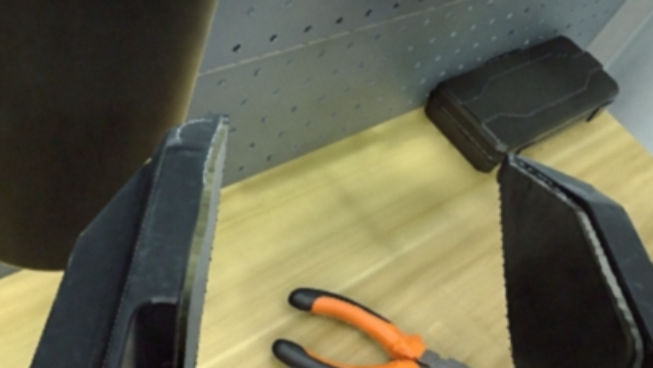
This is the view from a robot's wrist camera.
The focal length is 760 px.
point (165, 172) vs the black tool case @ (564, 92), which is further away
the black tool case @ (564, 92)
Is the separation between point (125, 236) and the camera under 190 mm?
yes
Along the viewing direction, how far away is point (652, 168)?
approx. 710 mm
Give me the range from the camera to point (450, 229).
approx. 564 mm
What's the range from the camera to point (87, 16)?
approx. 142 mm
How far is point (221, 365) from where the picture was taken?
approx. 430 mm
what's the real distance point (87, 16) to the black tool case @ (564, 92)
approx. 582 mm
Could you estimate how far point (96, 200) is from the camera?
approx. 185 mm
